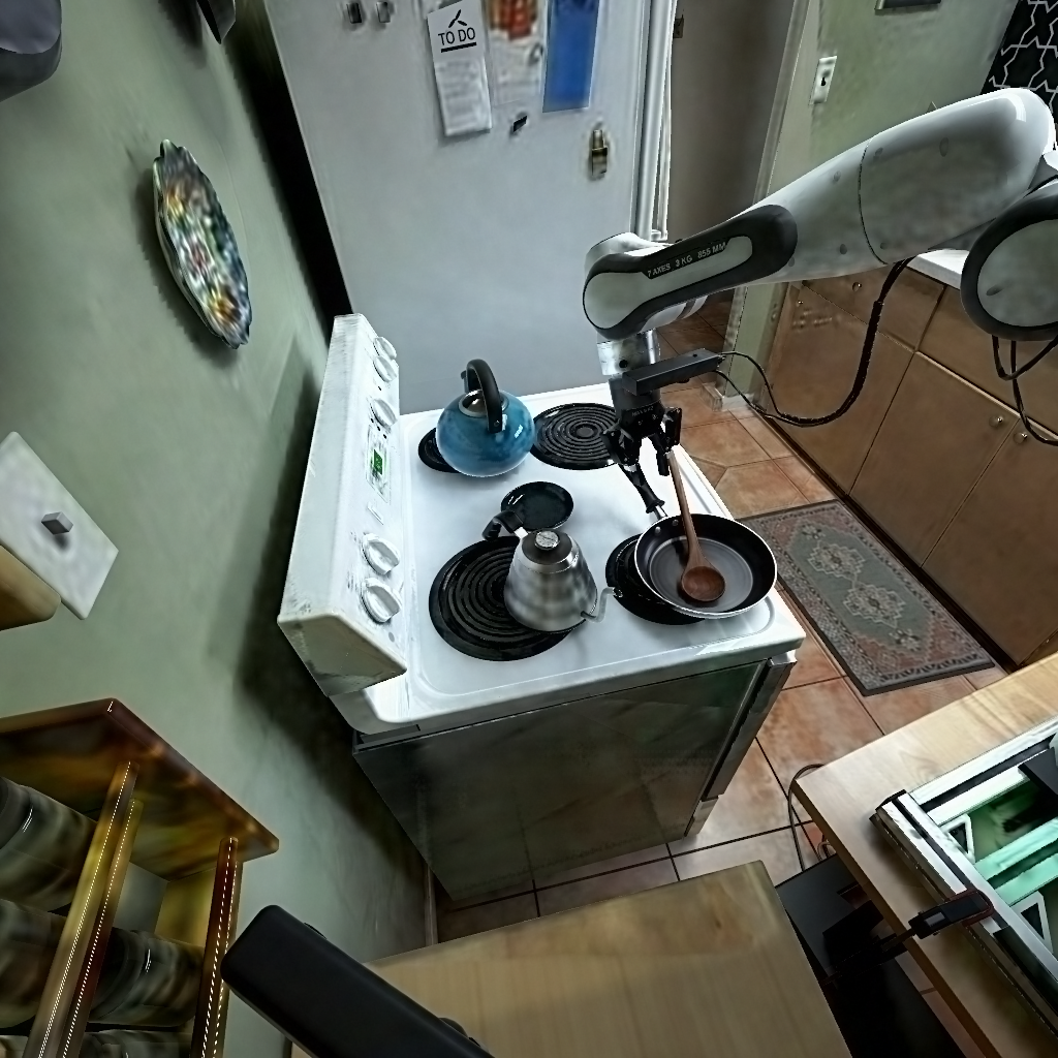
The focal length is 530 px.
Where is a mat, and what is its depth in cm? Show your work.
Position in the image: (897, 647)
Endpoints: (771, 511), (930, 681)
Apparent size = sqrt((930 - 771)**2 + (681 - 511)**2) = 233 px
Actual size ~ 80.0 cm
Distance = focal length * actual size / apparent size = 530 * 80.0 / 233 = 182.0 cm
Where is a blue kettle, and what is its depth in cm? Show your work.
Position in the image: (491, 445)
Endpoints: (443, 458), (512, 395)
Apparent size = sqrt((512 - 443)**2 + (458 - 395)**2) = 93 px
Actual size ~ 18.4 cm
Distance = focal length * actual size / apparent size = 530 * 18.4 / 93 = 104.9 cm
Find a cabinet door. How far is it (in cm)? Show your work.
Position in the image: (900, 495)
Endpoints: (877, 524), (969, 383)
Apparent size = sqrt((969 - 877)**2 + (524 - 383)**2) = 168 px
Actual size ~ 60.6 cm
Distance = focal length * actual size / apparent size = 530 * 60.6 / 168 = 191.2 cm
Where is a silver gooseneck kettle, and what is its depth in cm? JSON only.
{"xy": [569, 586], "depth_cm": 73.2}
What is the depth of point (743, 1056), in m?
0.484
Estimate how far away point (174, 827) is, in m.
0.351
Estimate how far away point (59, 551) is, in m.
0.355
